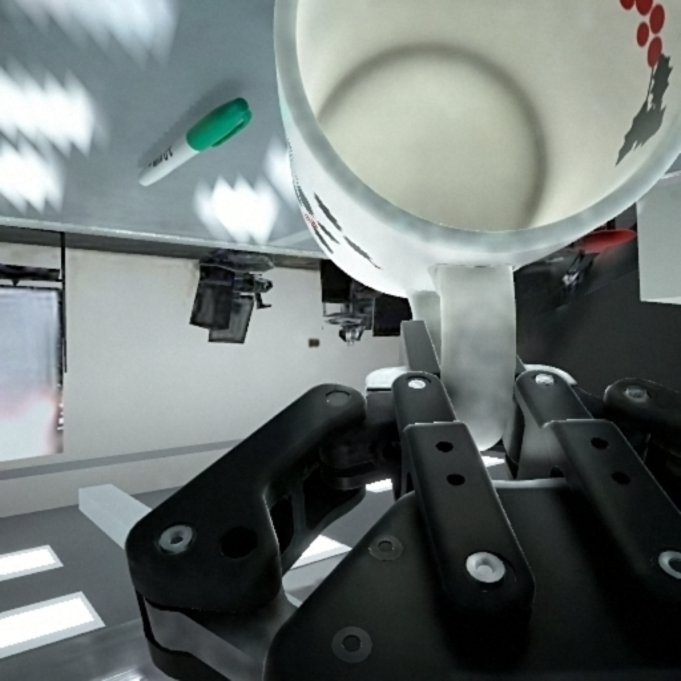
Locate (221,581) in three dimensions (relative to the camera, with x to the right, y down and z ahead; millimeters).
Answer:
(-17, 35, 78)

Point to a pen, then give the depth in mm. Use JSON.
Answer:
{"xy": [177, 156], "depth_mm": 297}

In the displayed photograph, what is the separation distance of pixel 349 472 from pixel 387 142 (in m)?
0.133

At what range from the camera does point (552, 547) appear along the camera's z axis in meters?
0.083

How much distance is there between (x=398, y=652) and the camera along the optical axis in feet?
0.225

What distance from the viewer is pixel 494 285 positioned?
122 mm

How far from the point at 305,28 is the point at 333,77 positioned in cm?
6.5

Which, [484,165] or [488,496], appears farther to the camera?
[484,165]

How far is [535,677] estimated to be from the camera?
0.065 meters

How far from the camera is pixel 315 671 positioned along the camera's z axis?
6.7cm

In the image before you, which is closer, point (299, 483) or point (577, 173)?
point (299, 483)

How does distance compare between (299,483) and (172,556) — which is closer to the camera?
(172,556)

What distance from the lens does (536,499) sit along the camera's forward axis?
0.093 metres

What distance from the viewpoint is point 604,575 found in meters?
0.079

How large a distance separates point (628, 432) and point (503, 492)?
4.1 cm

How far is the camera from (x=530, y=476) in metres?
0.116

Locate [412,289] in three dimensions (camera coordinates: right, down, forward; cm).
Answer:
(2.3, -1.6, 17.4)
